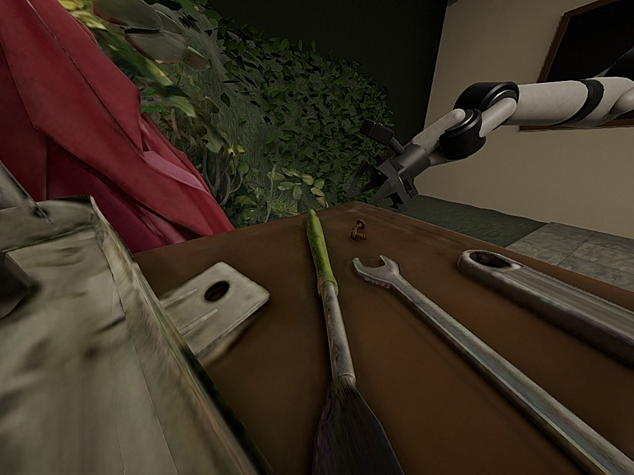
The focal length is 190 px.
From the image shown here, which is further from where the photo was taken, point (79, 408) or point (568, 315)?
point (568, 315)

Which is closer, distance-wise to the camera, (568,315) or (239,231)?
(568,315)

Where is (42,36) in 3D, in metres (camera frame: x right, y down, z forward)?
(-0.401, -0.294, 0.279)

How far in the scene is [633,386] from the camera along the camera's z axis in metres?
0.050

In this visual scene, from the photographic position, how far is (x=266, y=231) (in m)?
0.145

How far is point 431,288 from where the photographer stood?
84 millimetres

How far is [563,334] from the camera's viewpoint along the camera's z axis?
0.063 metres

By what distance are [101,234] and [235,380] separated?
0.129 metres

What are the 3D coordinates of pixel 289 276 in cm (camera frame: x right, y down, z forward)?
(-1.4, 2.0, 9.5)

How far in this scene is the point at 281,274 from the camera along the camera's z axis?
0.097 meters

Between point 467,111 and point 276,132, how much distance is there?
1517mm

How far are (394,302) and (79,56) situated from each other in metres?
0.606

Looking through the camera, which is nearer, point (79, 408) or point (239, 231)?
point (79, 408)

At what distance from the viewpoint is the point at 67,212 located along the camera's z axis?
12.9cm

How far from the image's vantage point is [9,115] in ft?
0.860

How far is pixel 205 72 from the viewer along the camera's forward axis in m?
0.864

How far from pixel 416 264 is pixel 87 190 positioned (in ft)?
1.691
